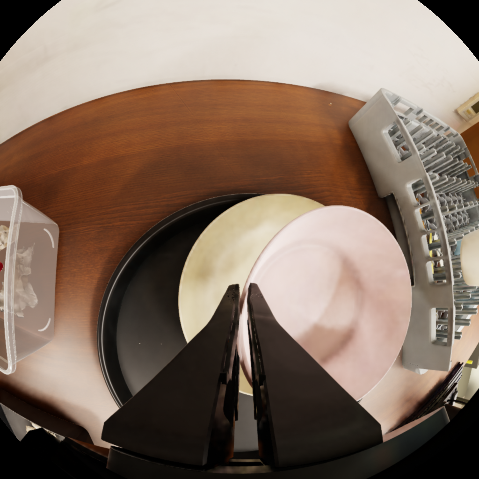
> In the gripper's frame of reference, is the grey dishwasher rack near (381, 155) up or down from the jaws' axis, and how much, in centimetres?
The TCP, moving up or down in the gripper frame to center on the grey dishwasher rack near (381, 155), needs to go 5.6 cm up.
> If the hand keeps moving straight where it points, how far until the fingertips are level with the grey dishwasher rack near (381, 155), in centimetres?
The grey dishwasher rack near (381, 155) is 22.4 cm ahead.
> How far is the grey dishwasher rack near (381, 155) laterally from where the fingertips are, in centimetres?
For the grey dishwasher rack near (381, 155): 22.6 cm to the right.
